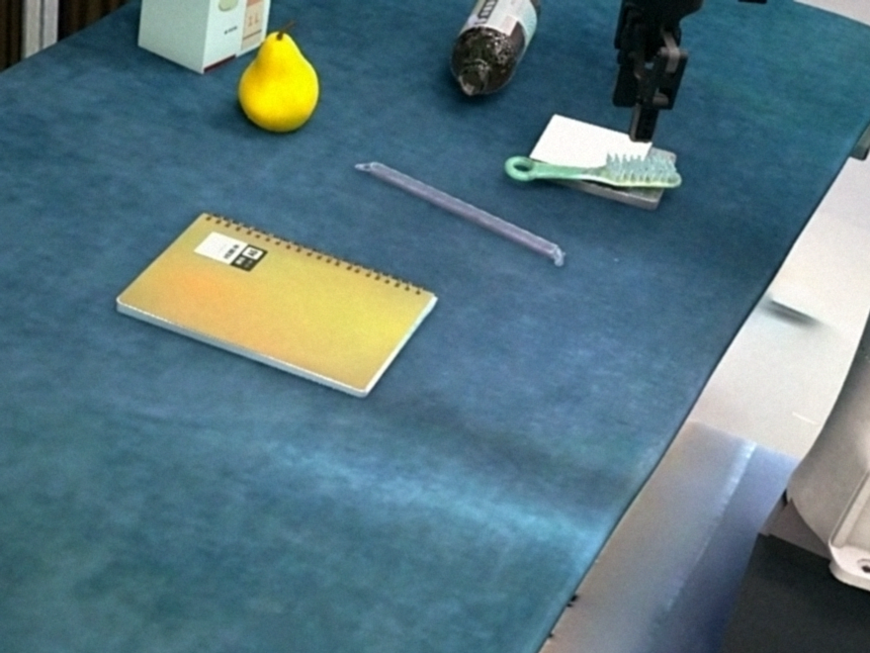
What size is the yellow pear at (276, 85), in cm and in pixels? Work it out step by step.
Real size ≈ 8.2 cm
Edges: (261, 45), (294, 129)
Size in the image = √((294 - 261)² + (129 - 45)²) = 90 px
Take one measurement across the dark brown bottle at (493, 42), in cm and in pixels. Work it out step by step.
Real size ≈ 6.5 cm
Edges: (462, 27), (522, 56)
Size in the image = √((522 - 462)² + (56 - 27)²) = 67 px
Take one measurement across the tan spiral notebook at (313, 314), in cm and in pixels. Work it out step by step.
Real size ≈ 21.1 cm
Edges: (157, 259), (403, 346)
Size in the image = √((403 - 157)² + (346 - 259)²) = 261 px
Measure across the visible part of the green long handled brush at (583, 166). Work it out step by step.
Real size ≈ 16.0 cm
Edges: (505, 162), (676, 172)
Size in the image = √((676 - 505)² + (172 - 162)²) = 171 px
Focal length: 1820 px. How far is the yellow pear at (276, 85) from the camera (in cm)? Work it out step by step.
Depth = focal length × real size / size in the image = 1820 × 8.2 / 90 = 165.8 cm
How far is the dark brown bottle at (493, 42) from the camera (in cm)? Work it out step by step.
Depth = focal length × real size / size in the image = 1820 × 6.5 / 67 = 176.6 cm
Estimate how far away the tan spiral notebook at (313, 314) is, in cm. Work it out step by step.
Depth = focal length × real size / size in the image = 1820 × 21.1 / 261 = 147.1 cm
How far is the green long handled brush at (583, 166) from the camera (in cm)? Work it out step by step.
Depth = focal length × real size / size in the image = 1820 × 16.0 / 171 = 170.3 cm
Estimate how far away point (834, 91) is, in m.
1.96
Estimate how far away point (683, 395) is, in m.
1.44
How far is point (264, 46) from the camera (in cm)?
163.4
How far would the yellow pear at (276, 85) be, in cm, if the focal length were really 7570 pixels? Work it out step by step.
Depth = focal length × real size / size in the image = 7570 × 8.2 / 90 = 689.7 cm
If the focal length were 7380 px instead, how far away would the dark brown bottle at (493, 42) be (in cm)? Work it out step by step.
Depth = focal length × real size / size in the image = 7380 × 6.5 / 67 = 716.0 cm
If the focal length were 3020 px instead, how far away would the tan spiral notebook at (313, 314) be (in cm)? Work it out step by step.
Depth = focal length × real size / size in the image = 3020 × 21.1 / 261 = 244.1 cm
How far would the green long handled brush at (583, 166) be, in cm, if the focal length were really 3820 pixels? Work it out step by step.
Depth = focal length × real size / size in the image = 3820 × 16.0 / 171 = 357.4 cm
